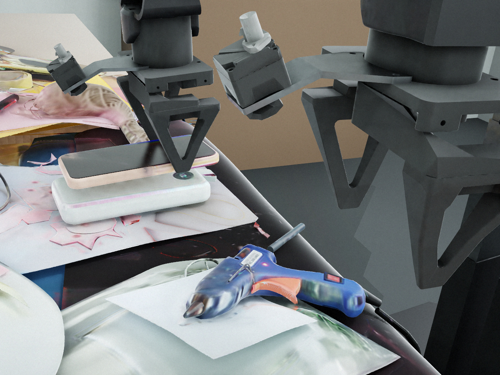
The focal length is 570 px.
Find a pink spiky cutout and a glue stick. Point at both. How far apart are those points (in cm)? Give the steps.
Pink spiky cutout: pixel (75, 233), depth ≈ 53.1 cm
Glue stick: pixel (272, 248), depth ≈ 51.9 cm
Gap across the image ≈ 18.3 cm
Depth gap = 53.1 − 51.9 = 1.2 cm
Total distance = √(gap across the image² + depth gap²) = √(18.3² + 1.2²) = 18.3 cm
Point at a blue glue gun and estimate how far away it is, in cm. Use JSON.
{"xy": [275, 279], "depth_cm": 43.3}
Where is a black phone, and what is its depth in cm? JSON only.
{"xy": [135, 163], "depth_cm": 55.7}
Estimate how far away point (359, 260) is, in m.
2.021
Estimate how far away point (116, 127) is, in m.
0.746
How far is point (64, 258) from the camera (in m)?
0.496
